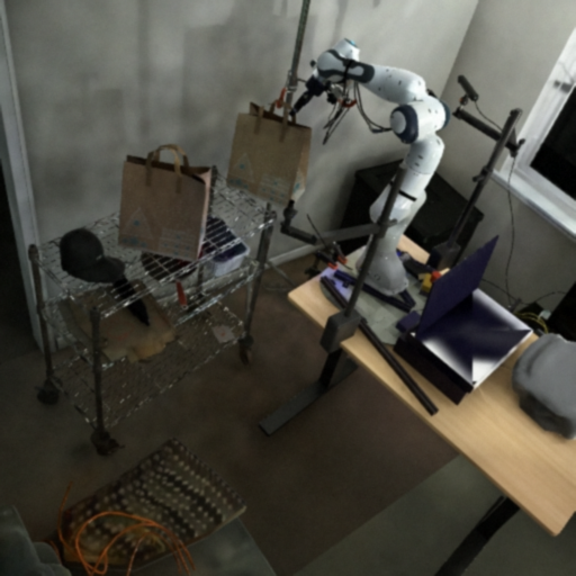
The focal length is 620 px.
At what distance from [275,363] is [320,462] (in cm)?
60.6

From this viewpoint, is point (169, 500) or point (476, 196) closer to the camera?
point (169, 500)

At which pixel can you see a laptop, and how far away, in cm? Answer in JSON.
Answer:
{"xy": [456, 333], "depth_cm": 219.7}

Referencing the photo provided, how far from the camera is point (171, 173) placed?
2162 millimetres

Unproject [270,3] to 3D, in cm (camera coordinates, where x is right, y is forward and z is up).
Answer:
(-7.1, 250.4, 115.4)

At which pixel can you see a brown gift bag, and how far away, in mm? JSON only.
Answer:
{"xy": [281, 144], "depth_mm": 2509}

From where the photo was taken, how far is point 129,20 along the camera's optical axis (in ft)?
7.181

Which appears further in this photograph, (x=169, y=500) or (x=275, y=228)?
(x=275, y=228)

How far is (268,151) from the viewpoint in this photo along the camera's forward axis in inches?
100.08

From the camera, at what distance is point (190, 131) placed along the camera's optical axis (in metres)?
2.710

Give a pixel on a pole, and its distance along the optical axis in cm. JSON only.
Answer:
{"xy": [294, 79], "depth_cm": 263.9}

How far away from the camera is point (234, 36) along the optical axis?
2507 millimetres

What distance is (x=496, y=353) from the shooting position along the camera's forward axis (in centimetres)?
216.6

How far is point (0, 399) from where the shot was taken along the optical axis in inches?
114.74

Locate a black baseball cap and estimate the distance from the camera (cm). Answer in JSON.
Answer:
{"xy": [81, 249], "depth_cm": 211.4}

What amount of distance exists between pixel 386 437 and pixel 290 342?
73.6 centimetres

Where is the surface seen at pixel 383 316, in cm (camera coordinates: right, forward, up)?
(36.4, 236.2, -11.0)

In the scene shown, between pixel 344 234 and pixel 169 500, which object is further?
pixel 169 500

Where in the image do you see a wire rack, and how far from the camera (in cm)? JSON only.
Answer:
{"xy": [107, 444], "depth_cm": 273.6}

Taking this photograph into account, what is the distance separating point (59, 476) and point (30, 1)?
75.11 inches

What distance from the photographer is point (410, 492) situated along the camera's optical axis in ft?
9.741

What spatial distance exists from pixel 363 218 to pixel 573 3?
145.7 centimetres
